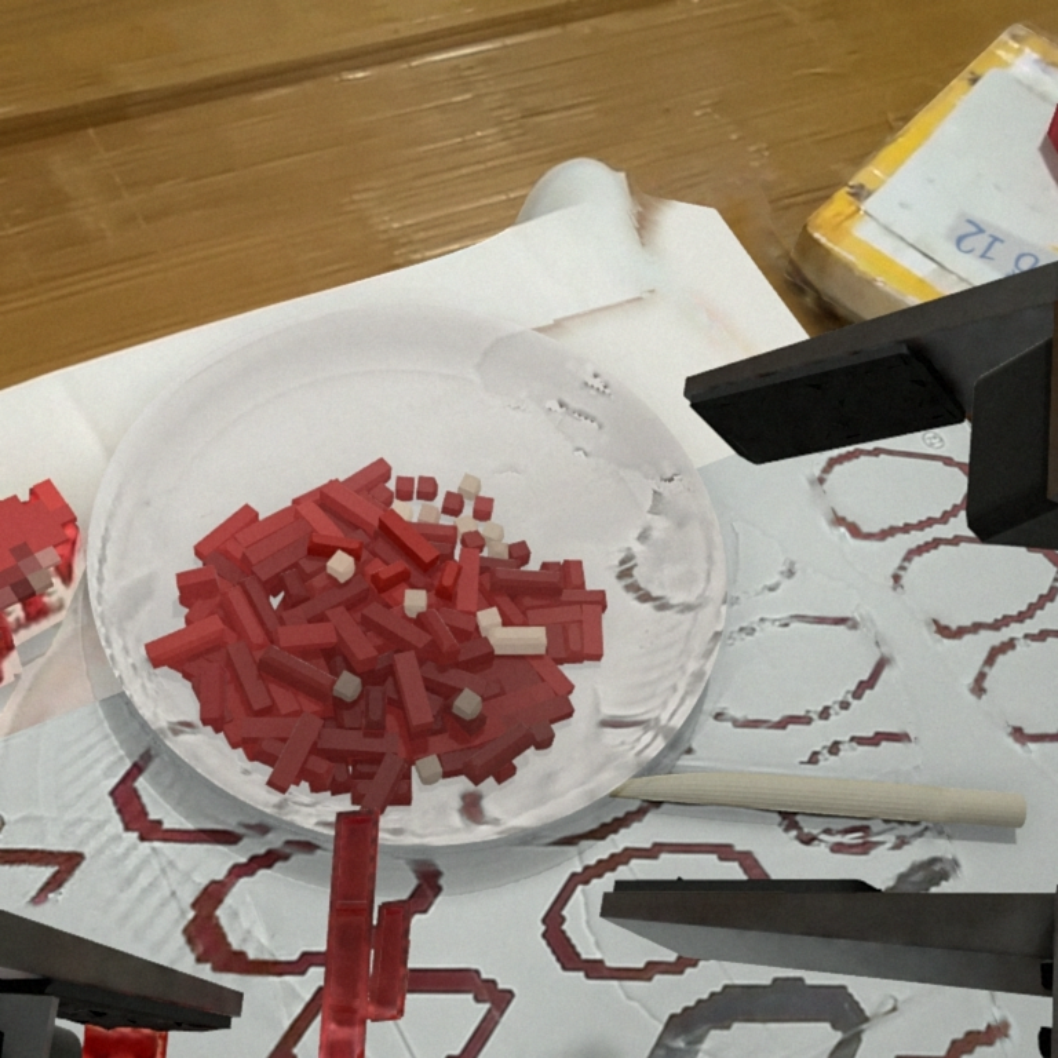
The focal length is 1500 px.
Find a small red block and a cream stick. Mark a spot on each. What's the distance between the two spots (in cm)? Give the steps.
Small red block: pixel (415, 544), depth ≈ 42.1 cm
Cream stick: pixel (752, 792), depth ≈ 40.3 cm
Gap across the image ≈ 11.4 cm
Depth gap = 42.1 − 40.3 = 1.8 cm
Total distance = √(gap across the image² + depth gap²) = √(11.4² + 1.8²) = 11.5 cm
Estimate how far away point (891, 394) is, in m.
0.26
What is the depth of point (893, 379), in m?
0.26
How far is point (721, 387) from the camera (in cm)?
27.1
